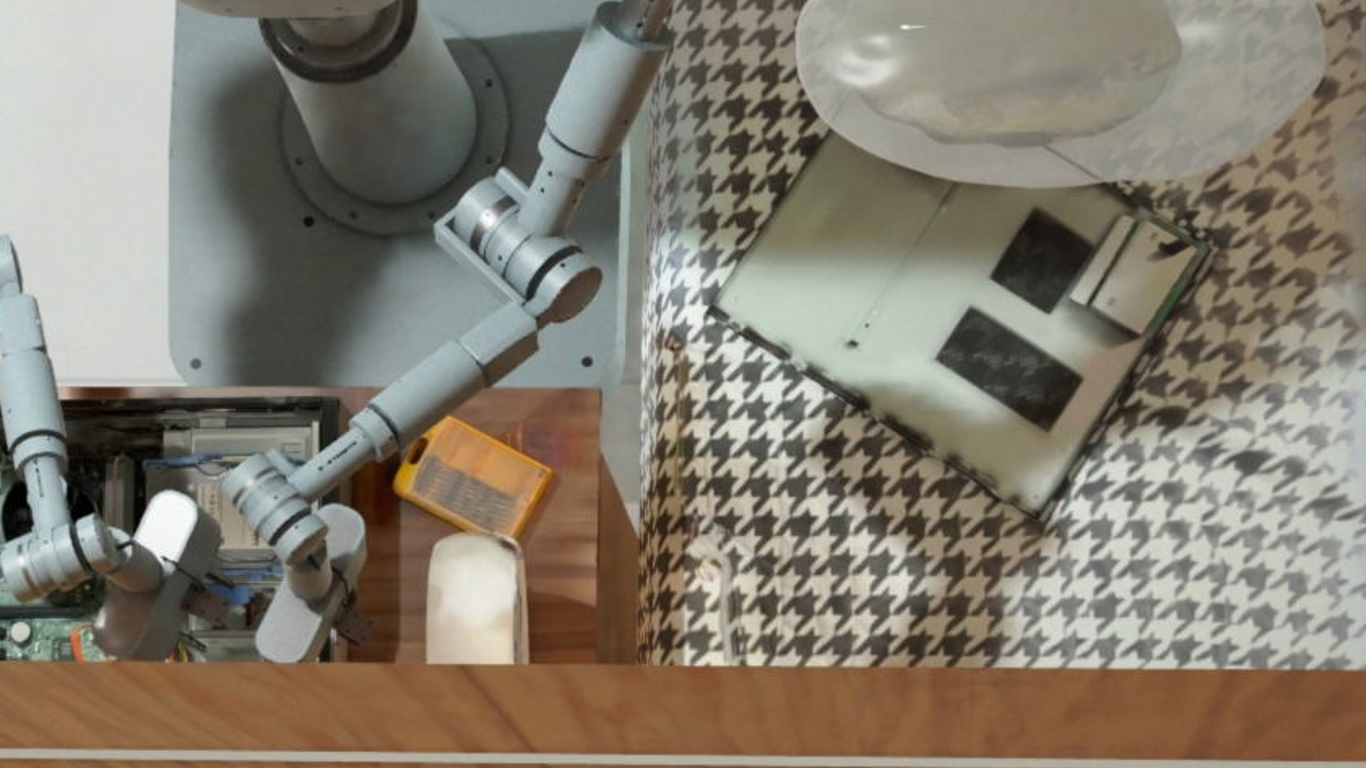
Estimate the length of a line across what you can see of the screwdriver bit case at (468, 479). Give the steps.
Physical span ~ 13.9 cm
Edges: (410, 449), (531, 512)
Apparent span = sqrt((531 - 410)**2 + (512 - 449)**2) = 136 px
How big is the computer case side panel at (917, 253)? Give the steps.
Physical span ~ 39.7 cm
Edges: (794, 177), (1125, 384)
Apparent span = sqrt((1125 - 794)**2 + (384 - 177)**2) = 390 px
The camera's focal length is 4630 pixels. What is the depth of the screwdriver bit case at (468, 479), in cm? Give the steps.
Depth = focal length * physical span / apparent span = 4630 * 13.9 / 136 = 473.2 cm
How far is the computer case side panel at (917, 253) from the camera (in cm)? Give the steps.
Depth = focal length * physical span / apparent span = 4630 * 39.7 / 390 = 471.3 cm
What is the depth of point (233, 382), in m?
5.088
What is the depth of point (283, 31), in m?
4.590
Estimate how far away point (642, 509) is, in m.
4.911
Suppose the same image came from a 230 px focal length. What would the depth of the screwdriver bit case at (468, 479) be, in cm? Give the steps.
Depth = focal length * physical span / apparent span = 230 * 13.9 / 136 = 23.5 cm
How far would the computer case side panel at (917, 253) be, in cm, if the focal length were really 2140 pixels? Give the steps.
Depth = focal length * physical span / apparent span = 2140 * 39.7 / 390 = 217.8 cm
